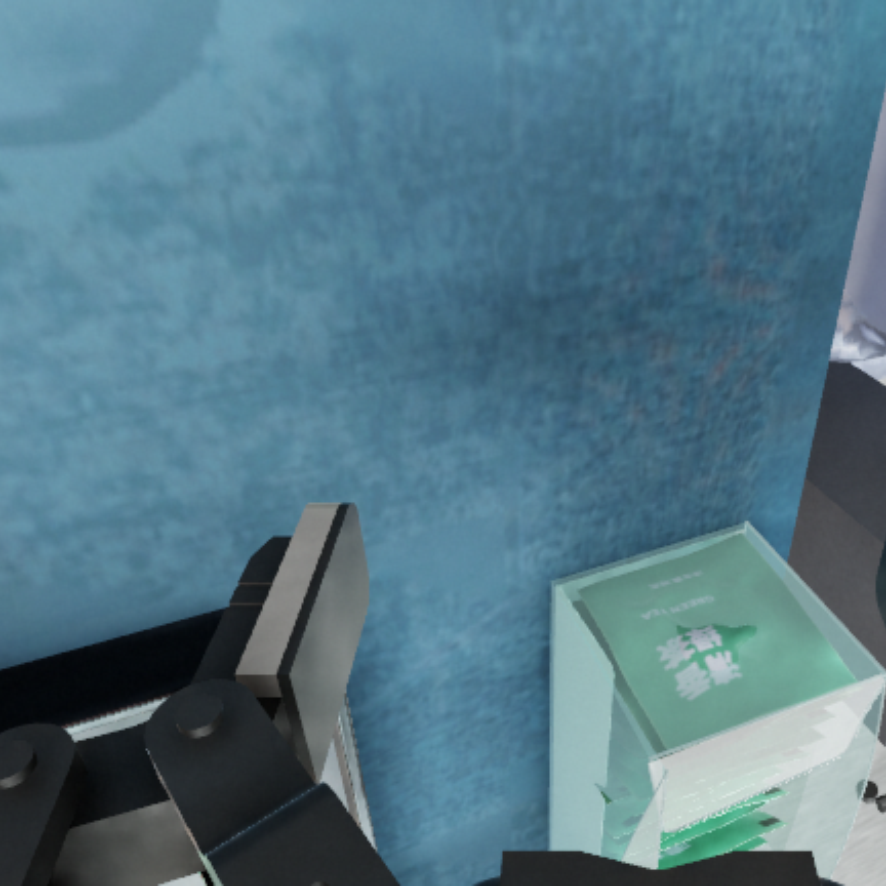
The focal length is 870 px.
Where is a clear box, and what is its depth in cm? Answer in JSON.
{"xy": [622, 698], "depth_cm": 30.1}
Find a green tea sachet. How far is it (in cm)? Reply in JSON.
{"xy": [722, 653], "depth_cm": 31.9}
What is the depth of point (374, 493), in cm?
29.4
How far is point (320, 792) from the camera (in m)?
0.085
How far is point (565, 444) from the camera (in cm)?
31.9
